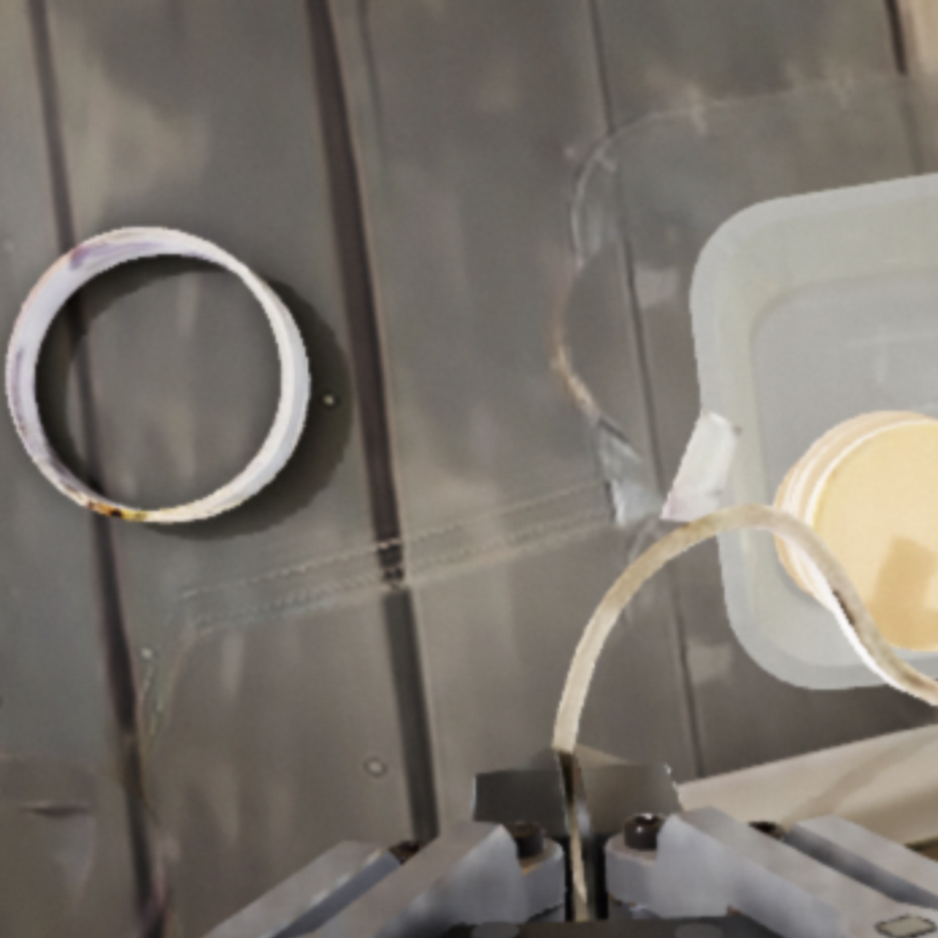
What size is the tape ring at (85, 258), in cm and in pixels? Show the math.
Actual size ≈ 8.7 cm
Edges: (5, 374), (307, 374)
Apparent size = 307 − 5 = 302 px
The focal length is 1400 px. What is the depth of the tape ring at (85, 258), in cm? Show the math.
Distance from the camera = focal length × actual size / apparent size = 1400 × 8.7 / 302 = 40.3 cm
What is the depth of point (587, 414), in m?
0.393
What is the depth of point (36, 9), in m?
0.418
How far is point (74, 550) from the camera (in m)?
0.410
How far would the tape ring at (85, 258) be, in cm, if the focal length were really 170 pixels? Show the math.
Distance from the camera = focal length × actual size / apparent size = 170 × 8.7 / 302 = 4.9 cm
